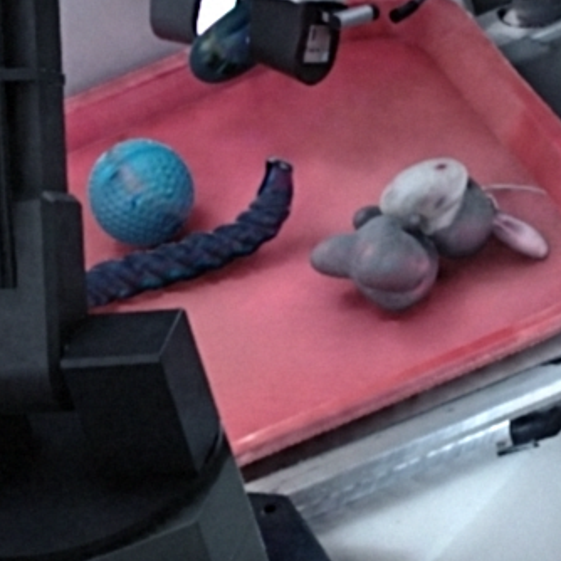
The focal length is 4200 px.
[request] Is the gray animal at [395, 241] less than 400 centimetres out from the lens? Return a boolean.
[reply] True
[request] Farther one, the point at [330, 27] or the point at [170, 548]? Reply in plain English.
[reply] Of the point at [330, 27] and the point at [170, 548], the one farther from the camera is the point at [330, 27].
[request] Estimate how far the blue ball at [155, 185] lies from the gray animal at [395, 241] in the physical scene. Answer in cm. Reply in plain English.
[reply] As the crow flies, the gray animal at [395, 241] to the blue ball at [155, 185] is 13 centimetres.
[request] Tell me the distance from the viewpoint to the point at [61, 304]. Answer in cm. Reply in plain English.
[reply] The camera sees the point at [61, 304] at a depth of 132 centimetres.
[request] What's the distance from my viewpoint to the blue ball at [155, 185] in cm? Reply in plain English.
[reply] The blue ball at [155, 185] appears at a camera distance of 161 centimetres.
[request] Please determine how far apart the point at [61, 304] and the dark blue twisted cord at [170, 271] are. Answer in cm. Reply in plain English.
[reply] In the real scene, the point at [61, 304] and the dark blue twisted cord at [170, 271] are separated by 28 centimetres, point to point.
[request] Please report the distance between the lens and the dark blue twisted cord at [170, 271]. Answer in cm. Reply in plain English.
[reply] The distance from the camera to the dark blue twisted cord at [170, 271] is 160 centimetres.
[request] How far is the point at [170, 548] to the point at [484, 414] in cm? Reply in plain English.
[reply] Taking depth into account, the point at [170, 548] and the point at [484, 414] are 19 centimetres apart.
